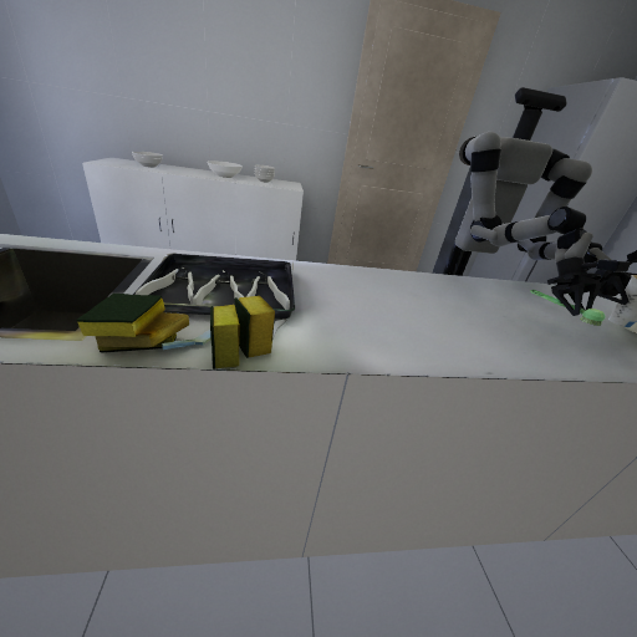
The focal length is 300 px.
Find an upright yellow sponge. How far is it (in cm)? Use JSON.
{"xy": [254, 340], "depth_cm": 56.7}
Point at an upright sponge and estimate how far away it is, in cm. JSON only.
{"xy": [219, 334], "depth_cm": 51.0}
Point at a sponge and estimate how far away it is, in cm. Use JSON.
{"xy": [151, 334], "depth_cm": 53.2}
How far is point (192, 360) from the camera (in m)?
0.559
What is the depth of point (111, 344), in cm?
52.4
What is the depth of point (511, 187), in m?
1.145
